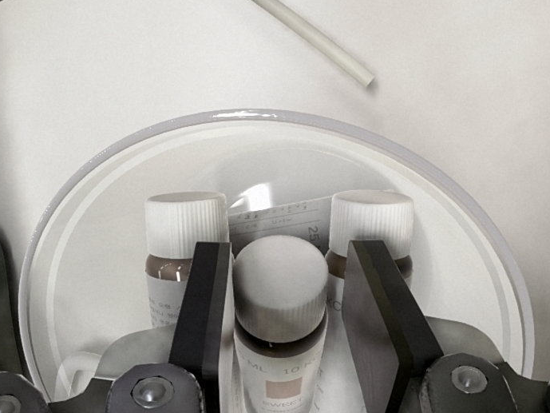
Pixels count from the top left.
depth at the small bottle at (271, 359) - 9.3 cm.
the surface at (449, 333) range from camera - 6.4 cm.
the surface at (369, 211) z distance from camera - 9.4 cm.
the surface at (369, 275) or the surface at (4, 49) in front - The surface at (369, 275).
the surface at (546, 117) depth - 12.6 cm.
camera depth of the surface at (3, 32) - 14.4 cm.
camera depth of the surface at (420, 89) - 13.0 cm.
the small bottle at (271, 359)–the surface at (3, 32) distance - 17.1 cm.
